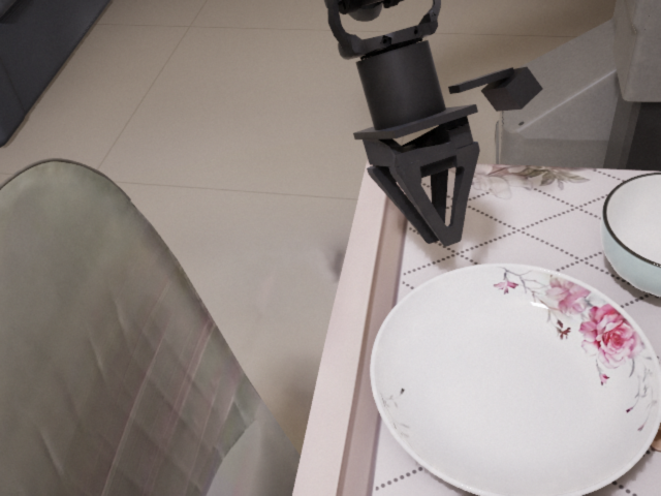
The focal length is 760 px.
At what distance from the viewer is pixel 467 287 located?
62.3 cm

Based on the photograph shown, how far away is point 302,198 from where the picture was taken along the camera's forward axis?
188.3 cm

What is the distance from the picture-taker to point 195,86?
2.288 m

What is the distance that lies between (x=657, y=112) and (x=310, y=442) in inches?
34.46

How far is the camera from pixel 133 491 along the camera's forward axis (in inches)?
28.47

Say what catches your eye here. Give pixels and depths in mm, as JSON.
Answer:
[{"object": "white plate", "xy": [532, 417], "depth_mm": 550}]

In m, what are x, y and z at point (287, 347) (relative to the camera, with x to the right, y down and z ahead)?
(-0.089, 0.206, 1.560)

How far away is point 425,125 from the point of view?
534mm

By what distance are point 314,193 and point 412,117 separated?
1.341m

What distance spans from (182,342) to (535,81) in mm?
474

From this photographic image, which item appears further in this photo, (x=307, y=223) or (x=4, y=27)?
(x=4, y=27)

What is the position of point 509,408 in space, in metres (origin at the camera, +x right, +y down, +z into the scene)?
(0.132, 0.118, 0.557)

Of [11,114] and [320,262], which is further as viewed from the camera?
[11,114]

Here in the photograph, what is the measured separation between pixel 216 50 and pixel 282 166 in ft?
2.173

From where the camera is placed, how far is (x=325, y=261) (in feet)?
5.652

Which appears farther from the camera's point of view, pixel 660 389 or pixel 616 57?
pixel 616 57

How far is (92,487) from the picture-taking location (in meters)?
0.667

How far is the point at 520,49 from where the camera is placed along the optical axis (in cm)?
227.5
